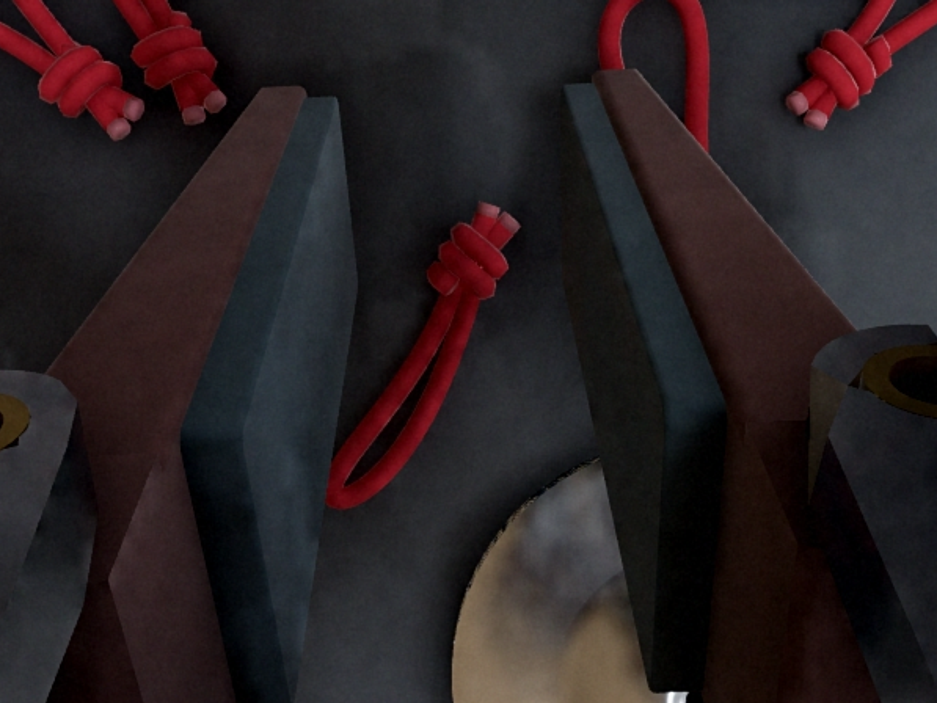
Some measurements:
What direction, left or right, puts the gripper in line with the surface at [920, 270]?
Right
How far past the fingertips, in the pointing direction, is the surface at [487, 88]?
About 2.0 centimetres
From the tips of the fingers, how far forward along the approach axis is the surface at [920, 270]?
About 1.1 centimetres
